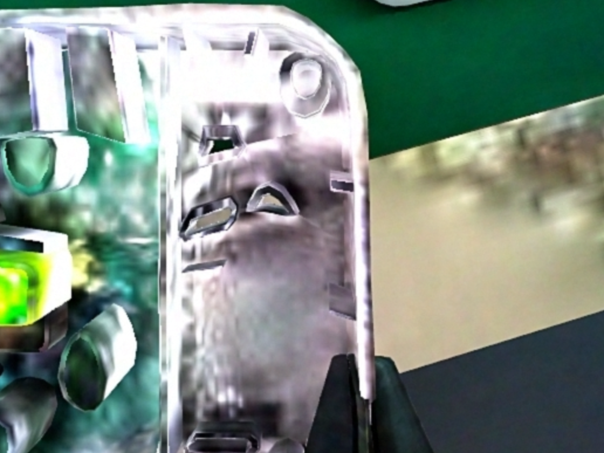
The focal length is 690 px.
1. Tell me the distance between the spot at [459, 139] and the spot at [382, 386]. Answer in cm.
8.7 cm.
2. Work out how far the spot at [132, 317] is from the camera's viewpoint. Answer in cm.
10.7 cm.
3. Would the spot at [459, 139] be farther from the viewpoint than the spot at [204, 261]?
Yes.
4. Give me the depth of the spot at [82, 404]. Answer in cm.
9.5 cm.
